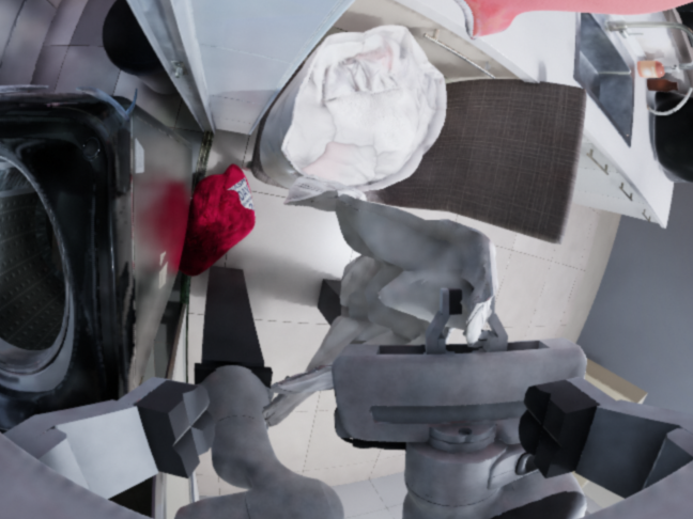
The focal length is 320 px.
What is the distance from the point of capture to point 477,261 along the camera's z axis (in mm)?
224

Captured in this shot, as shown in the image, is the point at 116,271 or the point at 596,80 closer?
the point at 116,271

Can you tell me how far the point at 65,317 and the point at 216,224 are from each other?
72.8 cm

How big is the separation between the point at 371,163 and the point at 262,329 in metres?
0.995

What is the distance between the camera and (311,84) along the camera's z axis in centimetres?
50.0

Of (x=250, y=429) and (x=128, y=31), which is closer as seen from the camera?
(x=250, y=429)

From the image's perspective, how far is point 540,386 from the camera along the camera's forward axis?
59mm

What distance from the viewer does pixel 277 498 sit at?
33.4cm

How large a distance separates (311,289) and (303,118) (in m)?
0.986

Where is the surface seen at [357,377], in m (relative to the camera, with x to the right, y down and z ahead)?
(0.008, 0.085, 0.219)

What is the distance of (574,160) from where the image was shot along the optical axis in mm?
539

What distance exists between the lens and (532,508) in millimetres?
170

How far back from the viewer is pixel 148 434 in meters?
0.051

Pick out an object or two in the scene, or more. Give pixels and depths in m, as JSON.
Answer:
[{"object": "white laundry bag", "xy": [273, 162], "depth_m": 0.683}, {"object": "soap bottle", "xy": [650, 65], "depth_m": 0.688}]

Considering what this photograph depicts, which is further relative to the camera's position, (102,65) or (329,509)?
(102,65)

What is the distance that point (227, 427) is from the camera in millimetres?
461

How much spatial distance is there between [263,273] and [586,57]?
5.330ft

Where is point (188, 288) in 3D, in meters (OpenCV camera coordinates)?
(-0.657, 0.119, 1.212)
